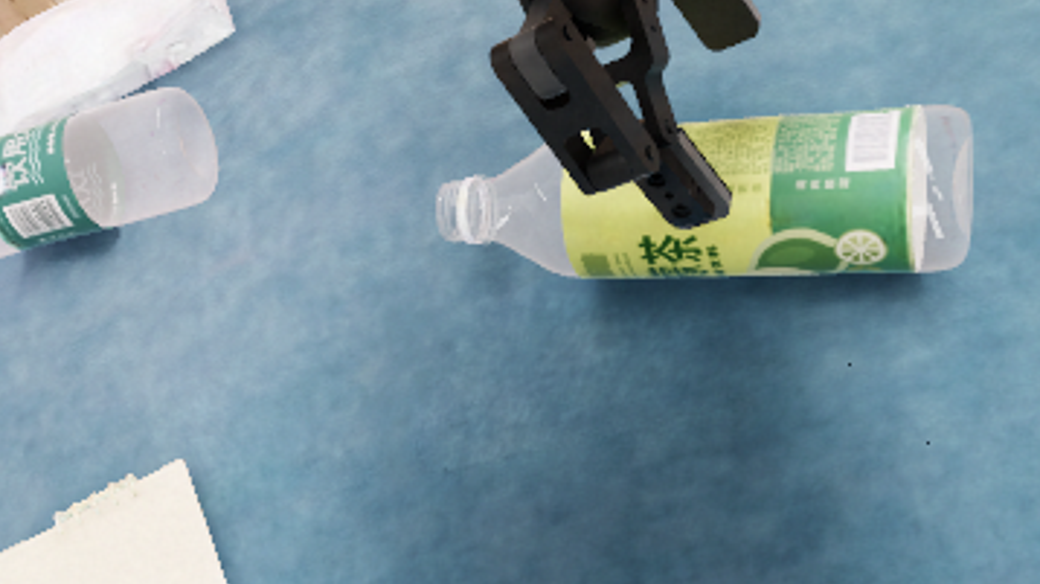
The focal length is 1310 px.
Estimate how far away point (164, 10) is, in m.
0.774
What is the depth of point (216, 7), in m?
0.768
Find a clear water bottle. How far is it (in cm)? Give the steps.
Location: (1, 199)
Endpoints: (22, 130), (53, 240)
Size in pixels = sqrt((53 - 22)**2 + (240 - 130)**2) = 114 px
Physical size ~ 5.9 cm
Distance from the camera = focal length * physical size / size in pixels = 1310 * 5.9 / 114 = 67.8 cm
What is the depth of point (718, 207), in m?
0.439
